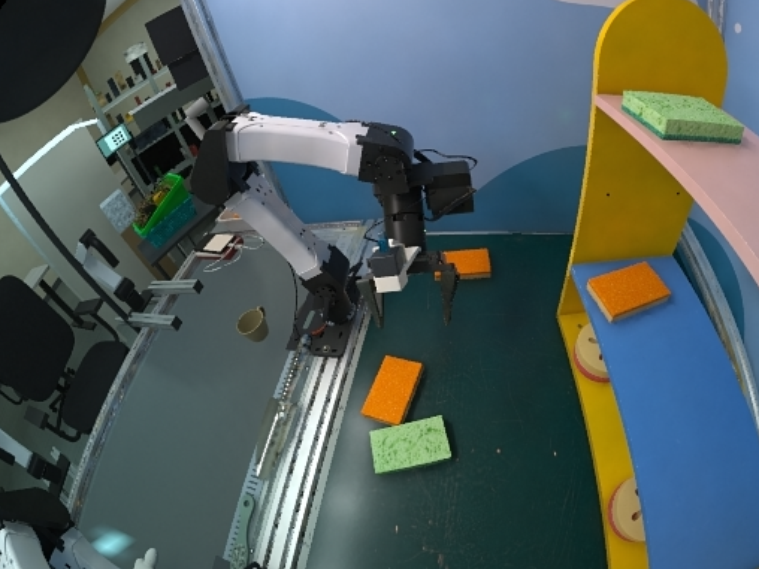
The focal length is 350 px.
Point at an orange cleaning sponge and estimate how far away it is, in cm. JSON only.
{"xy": [396, 383], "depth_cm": 56.2}
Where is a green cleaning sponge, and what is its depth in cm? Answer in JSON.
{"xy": [680, 124], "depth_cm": 19.8}
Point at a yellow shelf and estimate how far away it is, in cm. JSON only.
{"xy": [713, 445], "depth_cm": 27.5}
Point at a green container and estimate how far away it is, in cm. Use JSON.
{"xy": [171, 200], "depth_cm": 137.7}
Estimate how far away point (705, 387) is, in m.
0.320
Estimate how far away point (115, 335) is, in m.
1.324
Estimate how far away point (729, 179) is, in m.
0.170
